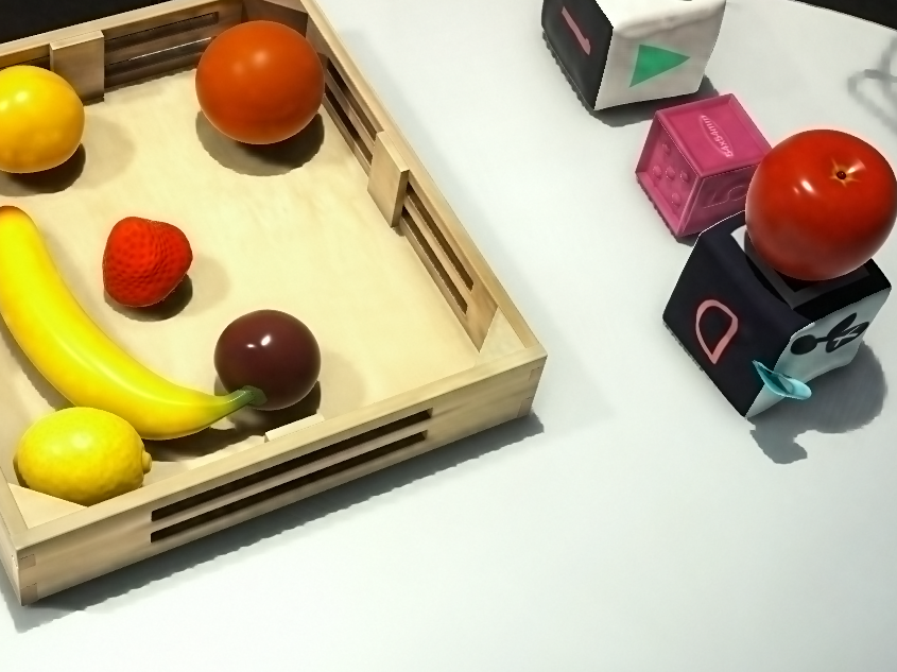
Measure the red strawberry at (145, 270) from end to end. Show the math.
Physical size ~ 4.6 cm
Opposite edges: (138, 306), (155, 220)
Apparent size = sqrt((155 - 138)**2 + (306 - 220)**2) = 88 px
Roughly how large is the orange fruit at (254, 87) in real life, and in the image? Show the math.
Physical size ~ 7.1 cm
Opposite edges: (215, 127), (304, 37)
Apparent size = sqrt((304 - 215)**2 + (127 - 37)**2) = 127 px
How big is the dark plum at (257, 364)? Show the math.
Physical size ~ 5.2 cm
Opposite edges: (221, 383), (314, 336)
Apparent size = sqrt((314 - 221)**2 + (383 - 336)**2) = 104 px
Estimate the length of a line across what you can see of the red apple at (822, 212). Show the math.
Physical size ~ 7.6 cm
Opposite edges: (822, 129), (822, 280)
Apparent size = 280 - 129 = 151 px
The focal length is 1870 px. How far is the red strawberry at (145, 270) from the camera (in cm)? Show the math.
Depth = focal length * physical size / apparent size = 1870 * 4.6 / 88 = 97.8 cm
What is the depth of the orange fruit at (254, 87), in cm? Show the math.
Depth = focal length * physical size / apparent size = 1870 * 7.1 / 127 = 104.5 cm
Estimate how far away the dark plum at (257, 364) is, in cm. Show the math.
Depth = focal length * physical size / apparent size = 1870 * 5.2 / 104 = 93.5 cm
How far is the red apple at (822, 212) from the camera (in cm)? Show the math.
Depth = focal length * physical size / apparent size = 1870 * 7.6 / 151 = 94.1 cm
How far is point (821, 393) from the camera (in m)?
1.033
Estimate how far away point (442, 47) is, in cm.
115.3
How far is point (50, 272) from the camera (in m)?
0.957
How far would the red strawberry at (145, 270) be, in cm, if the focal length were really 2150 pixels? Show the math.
Depth = focal length * physical size / apparent size = 2150 * 4.6 / 88 = 112.4 cm
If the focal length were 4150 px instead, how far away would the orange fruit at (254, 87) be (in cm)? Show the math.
Depth = focal length * physical size / apparent size = 4150 * 7.1 / 127 = 232.0 cm
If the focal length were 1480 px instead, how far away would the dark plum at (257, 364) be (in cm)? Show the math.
Depth = focal length * physical size / apparent size = 1480 * 5.2 / 104 = 74.0 cm
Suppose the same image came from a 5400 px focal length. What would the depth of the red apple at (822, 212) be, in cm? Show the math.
Depth = focal length * physical size / apparent size = 5400 * 7.6 / 151 = 271.8 cm
